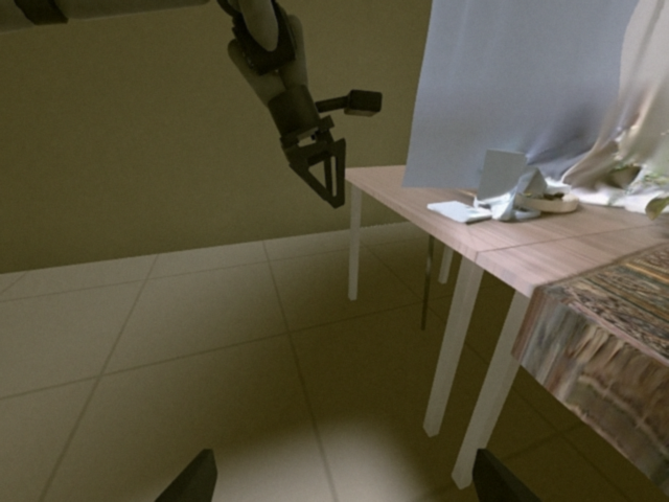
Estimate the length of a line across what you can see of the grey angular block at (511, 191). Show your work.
True size ≈ 16.4 cm
Opposite edges: (506, 219), (519, 152)
Apparent size = √((519 - 506)² + (219 - 152)²) = 68 px
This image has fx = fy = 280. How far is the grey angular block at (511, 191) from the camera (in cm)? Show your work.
Depth = focal length × true size / apparent size = 280 × 16.4 / 68 = 67.5 cm
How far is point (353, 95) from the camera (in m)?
0.34
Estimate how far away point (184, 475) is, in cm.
8.2
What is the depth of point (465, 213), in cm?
73.8
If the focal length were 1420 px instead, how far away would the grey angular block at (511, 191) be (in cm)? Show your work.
Depth = focal length × true size / apparent size = 1420 × 16.4 / 68 = 342.5 cm
